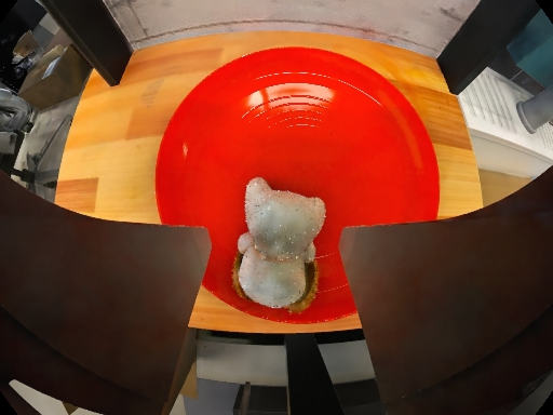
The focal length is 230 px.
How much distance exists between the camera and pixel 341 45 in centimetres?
16.6

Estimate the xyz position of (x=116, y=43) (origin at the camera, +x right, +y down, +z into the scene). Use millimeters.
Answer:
(-151, -154, 138)

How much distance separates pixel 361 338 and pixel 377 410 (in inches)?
10.53

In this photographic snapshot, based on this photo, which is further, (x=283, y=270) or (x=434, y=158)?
(x=434, y=158)

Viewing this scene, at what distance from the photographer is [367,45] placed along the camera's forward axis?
16.7 cm

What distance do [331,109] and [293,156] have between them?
0.157ft

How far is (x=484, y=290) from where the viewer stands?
23 millimetres

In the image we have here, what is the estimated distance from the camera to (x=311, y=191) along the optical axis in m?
0.139

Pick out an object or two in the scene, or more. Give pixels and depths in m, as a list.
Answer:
- white plush toy (284, 217): 0.096 m

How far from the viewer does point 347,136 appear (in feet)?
0.482

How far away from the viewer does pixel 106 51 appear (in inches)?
5.07

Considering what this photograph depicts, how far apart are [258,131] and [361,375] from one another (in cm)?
87.2

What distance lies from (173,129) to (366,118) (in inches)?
5.34

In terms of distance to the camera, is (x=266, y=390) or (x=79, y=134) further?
(x=266, y=390)

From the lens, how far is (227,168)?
142mm

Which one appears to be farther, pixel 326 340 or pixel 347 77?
pixel 326 340

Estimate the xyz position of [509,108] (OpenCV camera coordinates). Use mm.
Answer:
(300, -127, 163)

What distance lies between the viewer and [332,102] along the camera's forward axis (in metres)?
0.152
